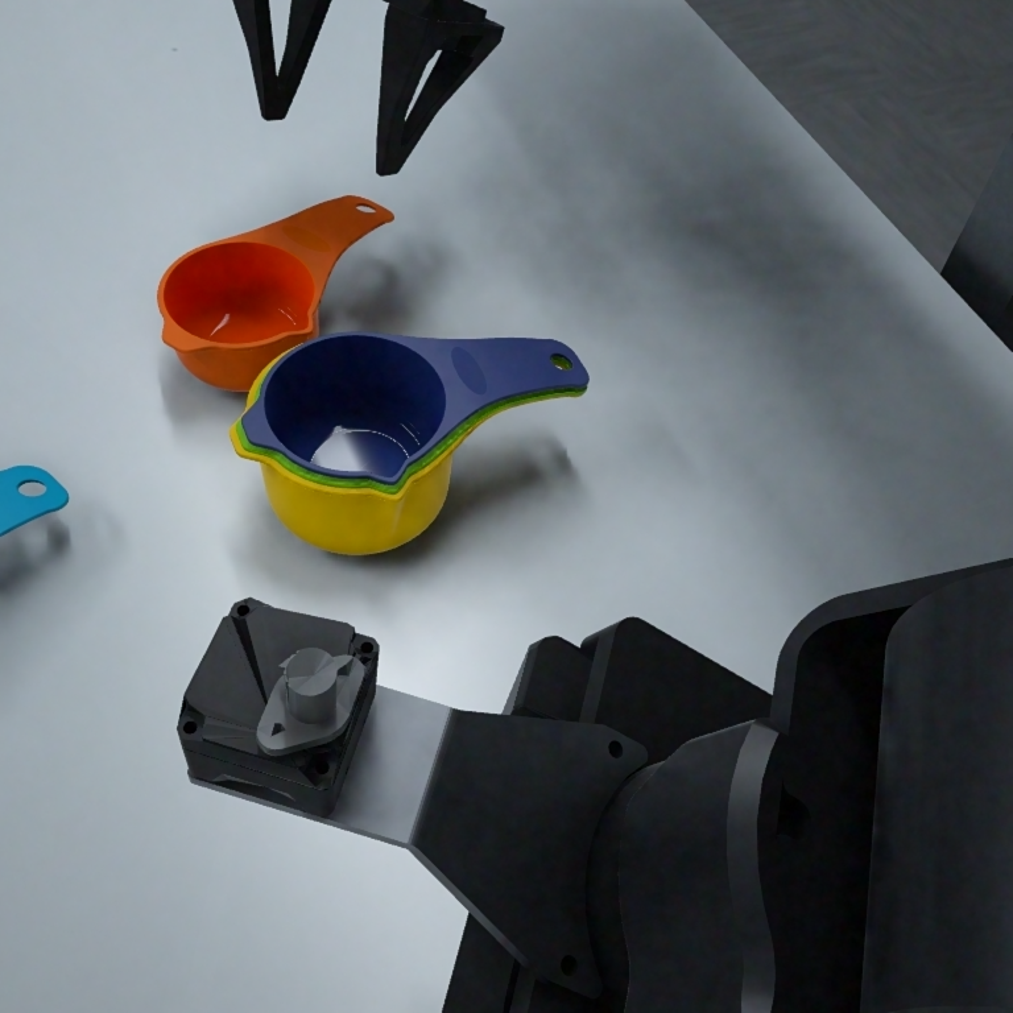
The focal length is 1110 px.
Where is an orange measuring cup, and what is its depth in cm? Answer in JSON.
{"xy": [257, 304], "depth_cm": 53.7}
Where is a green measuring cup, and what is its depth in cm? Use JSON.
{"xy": [433, 455], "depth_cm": 42.4}
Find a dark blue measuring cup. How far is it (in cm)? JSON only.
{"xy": [344, 417], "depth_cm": 48.2}
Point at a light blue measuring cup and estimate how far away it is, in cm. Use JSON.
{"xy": [11, 517], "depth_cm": 42.5}
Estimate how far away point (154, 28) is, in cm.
67.8
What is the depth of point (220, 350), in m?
0.475
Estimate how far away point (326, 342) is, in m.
0.453
